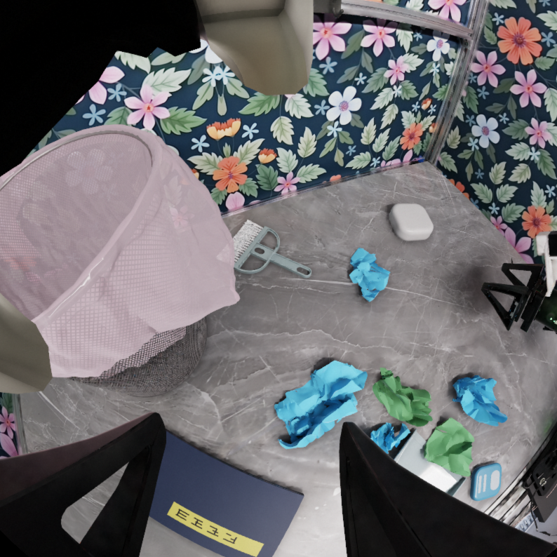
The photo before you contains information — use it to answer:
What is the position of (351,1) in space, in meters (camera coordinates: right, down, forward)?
(0.109, -0.414, 0.258)

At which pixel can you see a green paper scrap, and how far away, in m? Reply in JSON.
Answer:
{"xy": [396, 397], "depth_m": 0.354}

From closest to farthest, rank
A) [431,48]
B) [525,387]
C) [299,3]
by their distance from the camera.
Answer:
1. [299,3]
2. [525,387]
3. [431,48]

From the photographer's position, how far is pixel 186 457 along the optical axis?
1.013 ft

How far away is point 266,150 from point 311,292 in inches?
11.22

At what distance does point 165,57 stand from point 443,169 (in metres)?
0.78

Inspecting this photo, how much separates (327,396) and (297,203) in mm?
382

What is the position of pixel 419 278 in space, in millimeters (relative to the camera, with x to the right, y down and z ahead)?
(258, 6, 468)

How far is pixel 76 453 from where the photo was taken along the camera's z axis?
0.155ft

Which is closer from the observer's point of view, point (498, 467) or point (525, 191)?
point (498, 467)

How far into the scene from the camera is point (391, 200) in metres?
0.57

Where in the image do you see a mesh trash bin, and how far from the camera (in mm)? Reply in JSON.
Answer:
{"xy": [139, 387], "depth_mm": 294}

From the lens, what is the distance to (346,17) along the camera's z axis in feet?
1.01

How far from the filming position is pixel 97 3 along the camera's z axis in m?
0.01

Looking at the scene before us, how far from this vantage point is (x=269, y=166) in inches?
21.01

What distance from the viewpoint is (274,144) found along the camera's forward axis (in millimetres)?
496

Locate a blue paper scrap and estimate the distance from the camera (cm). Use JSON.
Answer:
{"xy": [309, 418], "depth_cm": 34.6}

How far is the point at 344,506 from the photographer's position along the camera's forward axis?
0.225ft

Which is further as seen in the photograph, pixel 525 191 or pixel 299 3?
pixel 525 191

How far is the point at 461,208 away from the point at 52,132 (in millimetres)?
857
